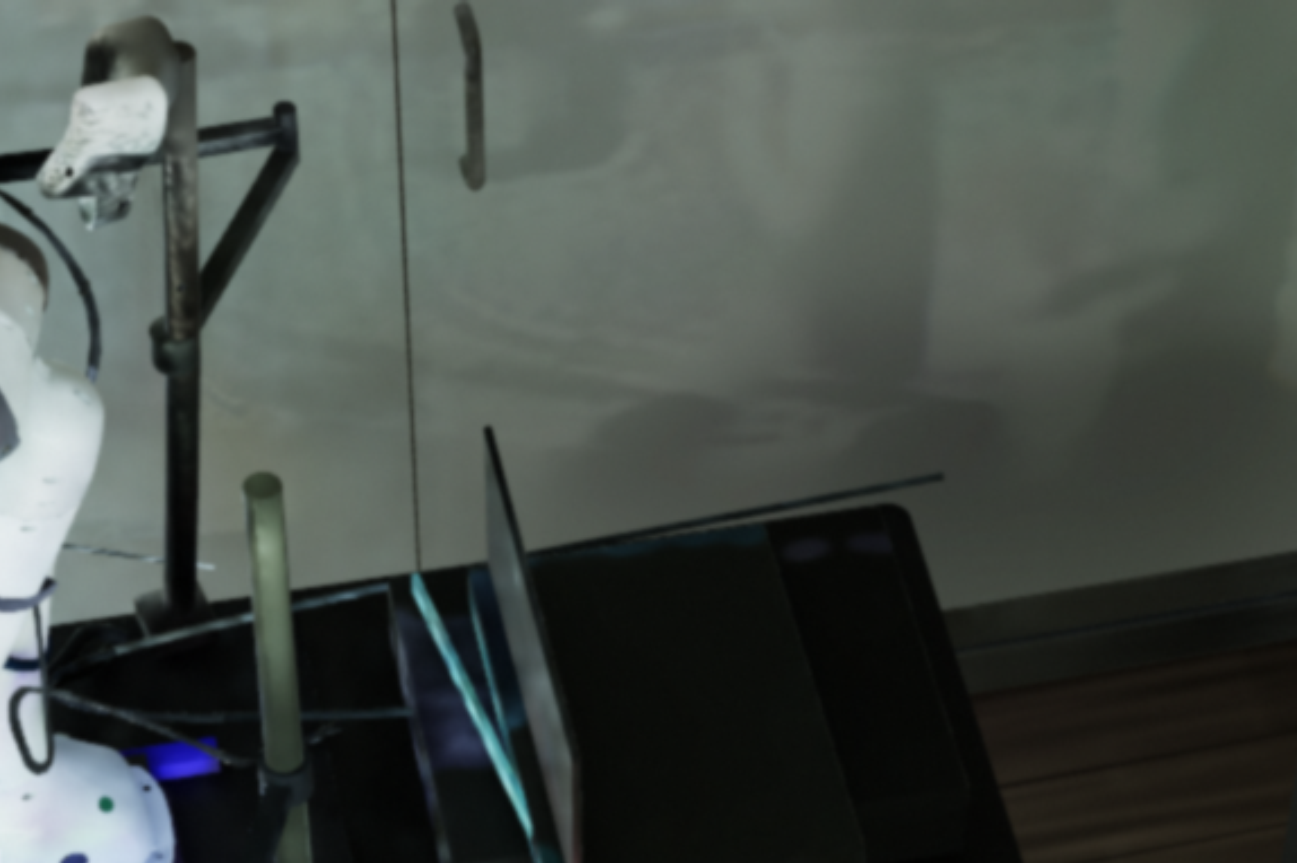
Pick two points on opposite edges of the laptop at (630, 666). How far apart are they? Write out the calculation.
Physical span ≈ 31.1 cm
Edge pixels: (472, 716), (792, 617)
Span in the image = √((792 - 472)² + (716 - 617)²) = 335 px
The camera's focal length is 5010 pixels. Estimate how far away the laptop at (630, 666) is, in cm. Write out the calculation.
Depth = focal length × physical span / span in the image = 5010 × 31.1 / 335 = 465.1 cm
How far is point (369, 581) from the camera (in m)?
4.78
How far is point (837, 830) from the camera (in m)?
4.39
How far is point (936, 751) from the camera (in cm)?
451.4
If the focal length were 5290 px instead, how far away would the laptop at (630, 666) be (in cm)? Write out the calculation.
Depth = focal length × physical span / span in the image = 5290 × 31.1 / 335 = 491.1 cm
